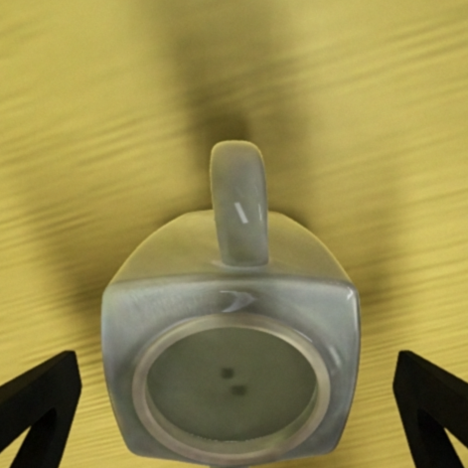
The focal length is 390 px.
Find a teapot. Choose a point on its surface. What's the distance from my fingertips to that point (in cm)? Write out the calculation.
Where the fingertips would meet: pixel (237, 368), depth ≈ 11.0 cm
Teapot: pixel (233, 340), depth ≈ 15.0 cm
Ahead = object depth - fingertip depth = 15.0 - 11.0 = 4.0 cm
Right of the fingertips ≈ -0.2 cm
Down from the fingertips ≈ 0.4 cm
Total distance = √(ahead² + right² + down²) = √(4.0² + (-0.2)² + 0.4²) = 4.0 cm
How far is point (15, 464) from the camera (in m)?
0.089
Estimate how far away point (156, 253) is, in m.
0.101
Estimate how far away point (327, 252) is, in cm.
10.4
